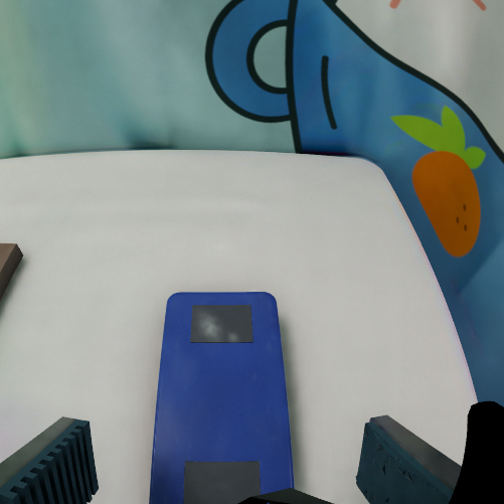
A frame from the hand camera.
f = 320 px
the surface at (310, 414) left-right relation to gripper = Right
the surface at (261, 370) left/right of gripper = Right
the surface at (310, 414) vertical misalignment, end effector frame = Down 1.4 cm
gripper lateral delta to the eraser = Right 0.4 cm
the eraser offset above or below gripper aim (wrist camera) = Up 0.7 cm
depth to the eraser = 12.4 cm
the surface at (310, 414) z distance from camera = 13.5 cm
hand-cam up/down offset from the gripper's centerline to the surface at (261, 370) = Up 1.3 cm
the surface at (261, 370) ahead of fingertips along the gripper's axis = 5.5 cm
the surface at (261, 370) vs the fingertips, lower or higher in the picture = Higher
